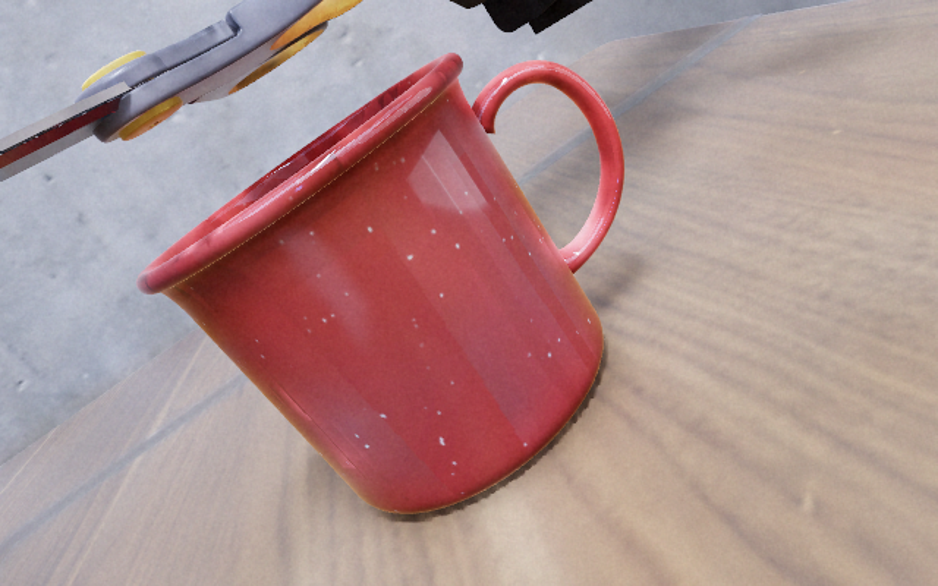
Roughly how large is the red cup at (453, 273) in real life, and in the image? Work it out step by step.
Actual size ≈ 10.4 cm
Opposite edges: (277, 408), (621, 146)
Size in the image = √((621 − 277)² + (408 − 146)²) = 432 px
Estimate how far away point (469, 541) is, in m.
0.141
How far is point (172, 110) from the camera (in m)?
0.138
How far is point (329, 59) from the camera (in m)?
0.532
